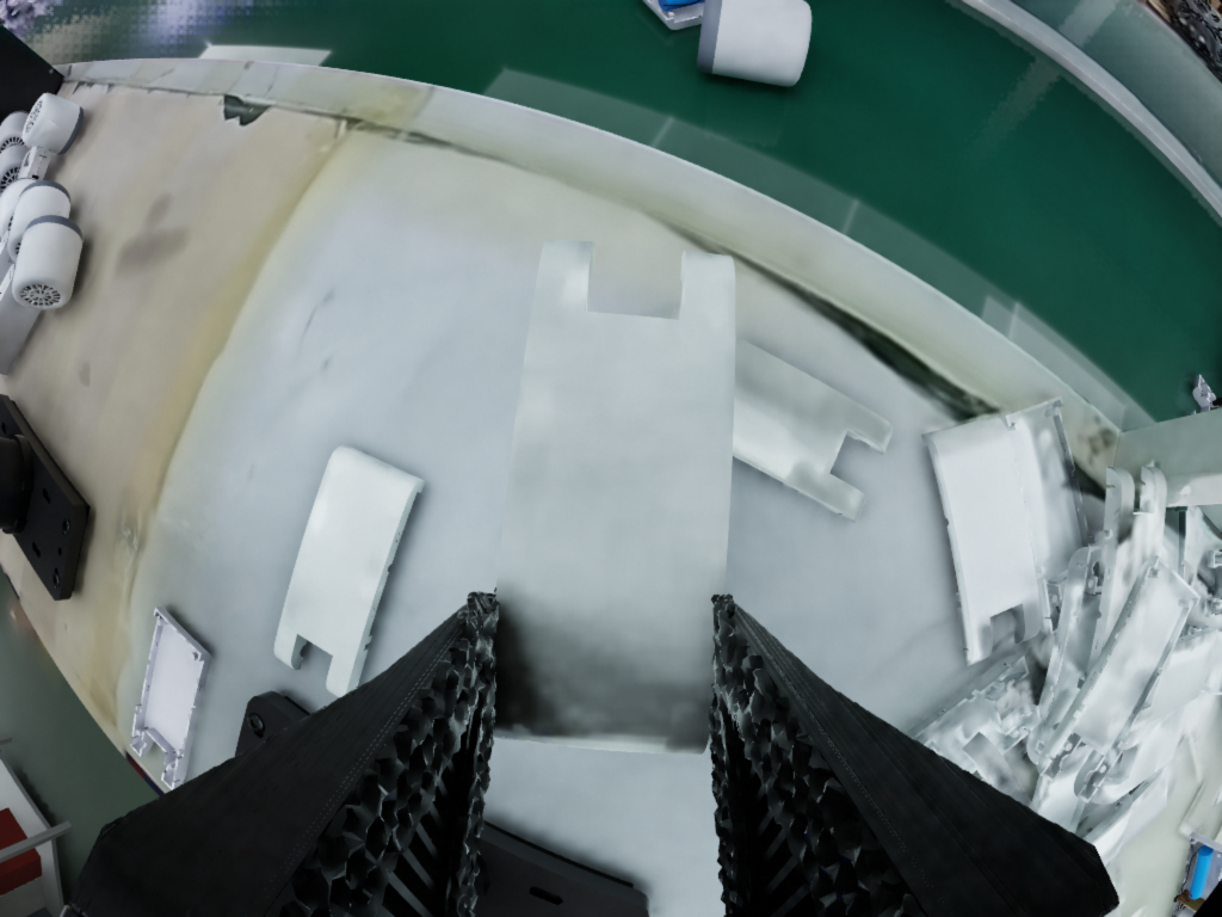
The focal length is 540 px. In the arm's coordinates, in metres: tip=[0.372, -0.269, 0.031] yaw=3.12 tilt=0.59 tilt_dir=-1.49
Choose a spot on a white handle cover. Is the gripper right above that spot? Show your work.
White handle cover: at (165, 697)
Spot straight below the gripper: (623, 568)
Error right in the image ≈ -0.250 m
Error up in the image ≈ -0.096 m
Image right, in the arm's axes = (cos(yaw), sin(yaw)) = (cos(3.12), sin(3.12)) = (-1.000, 0.022)
Image up, in the arm's axes = (-sin(yaw), cos(yaw)) = (-0.022, -1.000)
Move = error right × image right + error up × image up = -0.250 × (-1.000, 0.022) + (-0.096) × (-0.022, -1.000) = (0.252, 0.090) m
New position = tip + move = (0.372, -0.269) + (0.252, 0.090) = (0.624, -0.179) m
Length of the move = √(0.252² + 0.090²) = 0.268 m
Lined up (within 0.02 m)? 0.268 ≥ 0.02, so no
